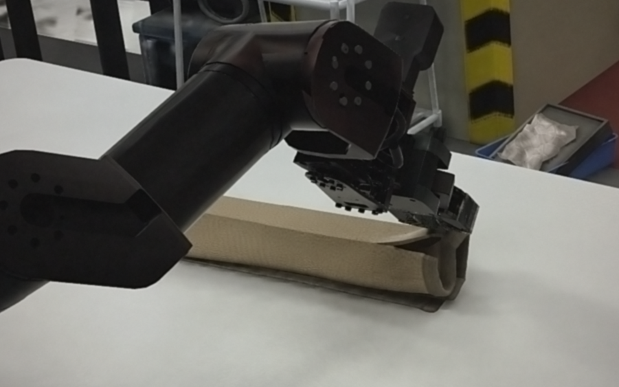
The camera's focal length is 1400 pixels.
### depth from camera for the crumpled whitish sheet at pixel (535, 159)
3.25 metres

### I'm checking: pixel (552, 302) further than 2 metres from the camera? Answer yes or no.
no

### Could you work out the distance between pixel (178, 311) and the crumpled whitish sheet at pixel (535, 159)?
2.02 metres

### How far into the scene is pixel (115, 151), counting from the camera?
0.91 metres

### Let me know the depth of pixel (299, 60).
0.94 metres

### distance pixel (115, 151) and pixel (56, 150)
0.84 metres

